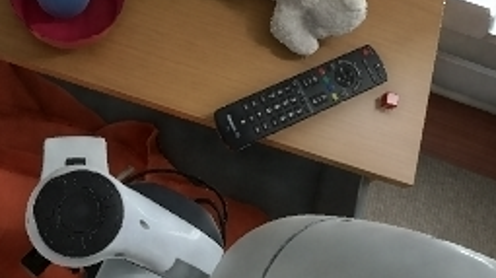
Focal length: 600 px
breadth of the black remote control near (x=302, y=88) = 48 mm
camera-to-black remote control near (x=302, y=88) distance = 676 mm
